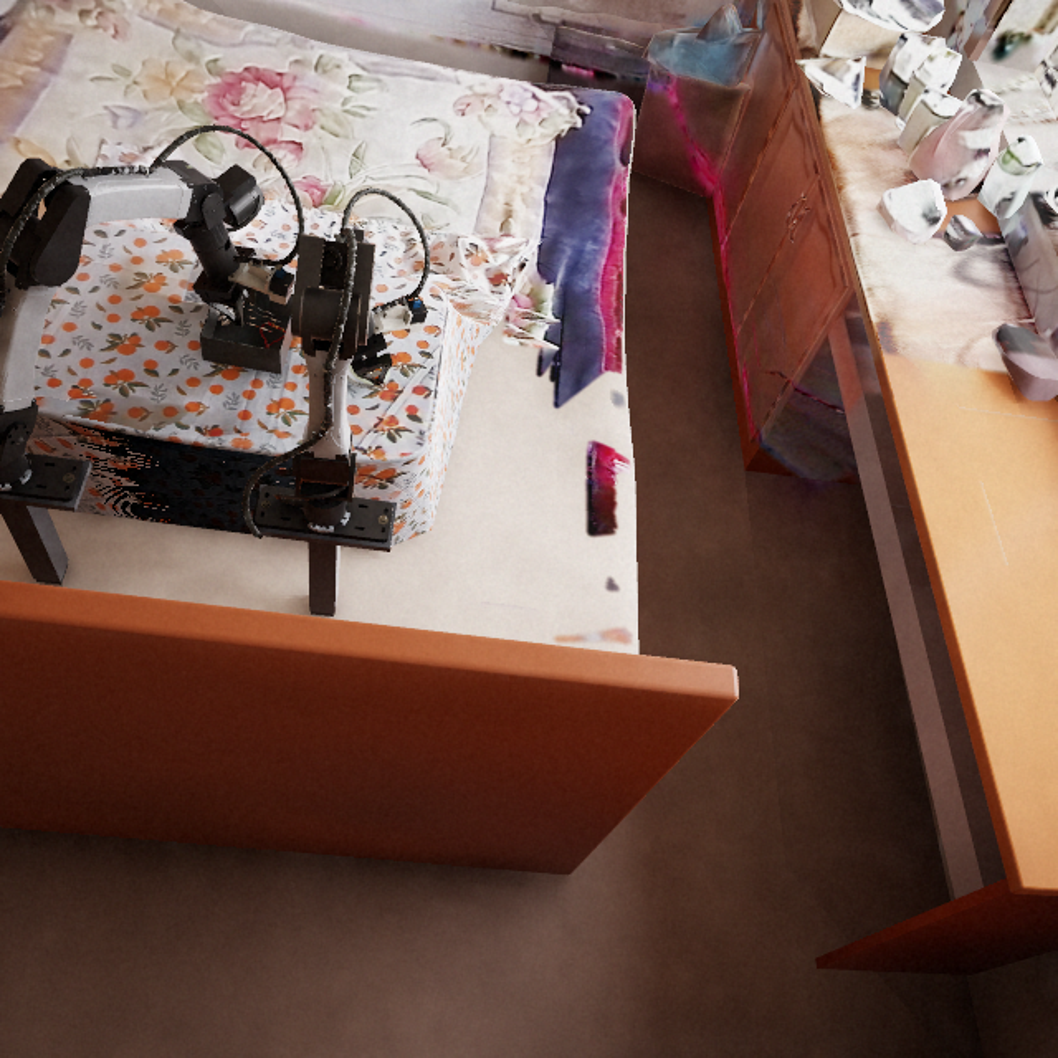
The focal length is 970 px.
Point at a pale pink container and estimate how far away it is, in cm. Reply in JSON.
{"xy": [967, 142], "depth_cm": 215.0}
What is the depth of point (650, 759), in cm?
142.5
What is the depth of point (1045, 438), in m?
1.920
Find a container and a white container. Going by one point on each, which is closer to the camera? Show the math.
Container: at (915, 48), depth ≈ 232.7 cm
White container: at (1024, 154), depth ≈ 209.8 cm
Compare the depths: 209.8 < 232.7
Answer: white container
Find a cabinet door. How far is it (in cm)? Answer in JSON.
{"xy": [789, 328], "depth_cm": 247.0}
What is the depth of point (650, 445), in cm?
271.3
